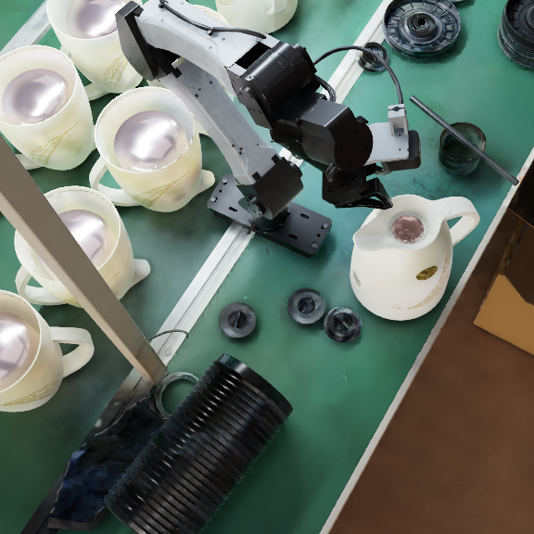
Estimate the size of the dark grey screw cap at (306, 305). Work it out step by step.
Actual size ≈ 5.8 cm
Edge pixels: (293, 318), (319, 293)
Apparent size = √((319 - 293)² + (318 - 293)²) = 36 px
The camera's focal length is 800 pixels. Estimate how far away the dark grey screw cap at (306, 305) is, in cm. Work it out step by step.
Depth = focal length × actual size / apparent size = 800 × 5.8 / 36 = 128.9 cm
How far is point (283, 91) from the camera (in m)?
0.887
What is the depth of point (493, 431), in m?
1.877
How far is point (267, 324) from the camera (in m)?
1.245
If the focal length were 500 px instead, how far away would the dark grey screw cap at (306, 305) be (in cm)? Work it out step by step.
Depth = focal length × actual size / apparent size = 500 × 5.8 / 36 = 80.6 cm
